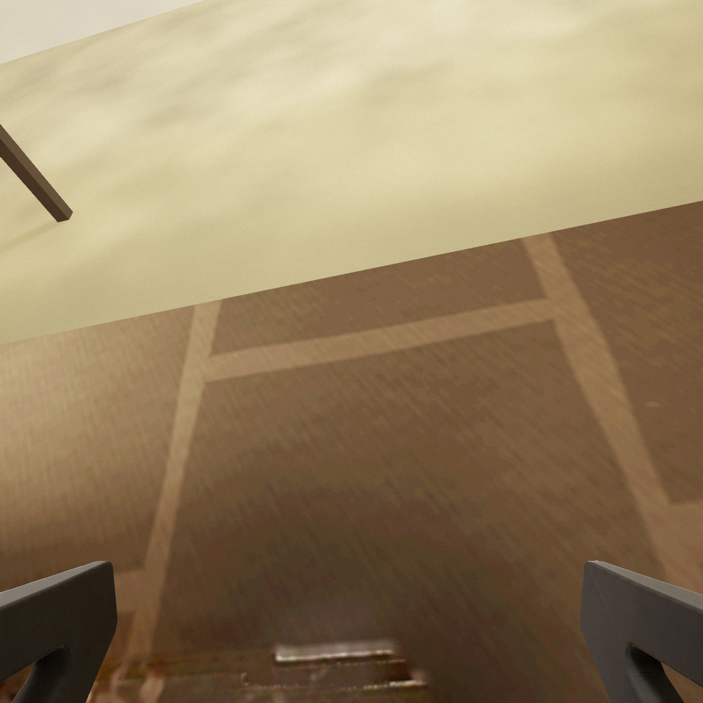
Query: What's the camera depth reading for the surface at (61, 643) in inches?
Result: ~2.9 in
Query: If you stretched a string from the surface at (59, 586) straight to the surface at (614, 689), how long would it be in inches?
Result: ~3.6 in
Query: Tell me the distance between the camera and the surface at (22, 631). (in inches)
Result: ~2.6 in
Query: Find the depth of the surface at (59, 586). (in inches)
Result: ~2.9 in
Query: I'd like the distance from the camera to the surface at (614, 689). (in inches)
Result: ~3.1 in
